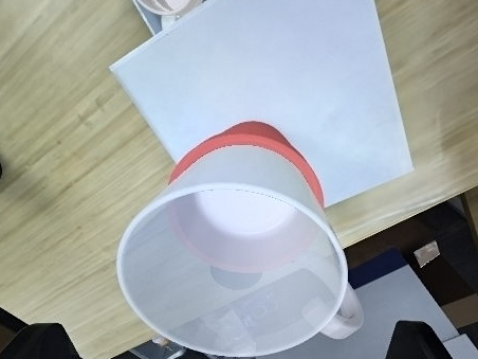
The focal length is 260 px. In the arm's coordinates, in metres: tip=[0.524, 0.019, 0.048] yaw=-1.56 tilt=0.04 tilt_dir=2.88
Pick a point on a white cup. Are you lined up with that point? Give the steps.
White cup: at (237, 268)
Going straight down, the gripper lands at: (251, 199)
Offset right in the image: about -0.007 m
Offset up in the image: about -0.026 m
Image right, in the arm's axes = (cos(yaw), sin(yaw)) = (cos(-1.56), sin(-1.56)) = (0.011, -1.000)
Image up, in the arm's axes = (-sin(yaw), cos(yaw)) = (1.000, 0.011)
Move = offset right * image right + offset up * image up = -0.007 * (0.011, -1.000) + (-0.026) * (1.000, 0.011) = (-0.026, 0.007) m
Goal = tip + move = (0.524, 0.019) + (-0.026, 0.007) = (0.498, 0.026) m
Distance to move = sqrt((-0.026)^2 + 0.007^2) = 0.027 m
Lined up (within 0.02 m)? 0.027 >= 0.02, so no
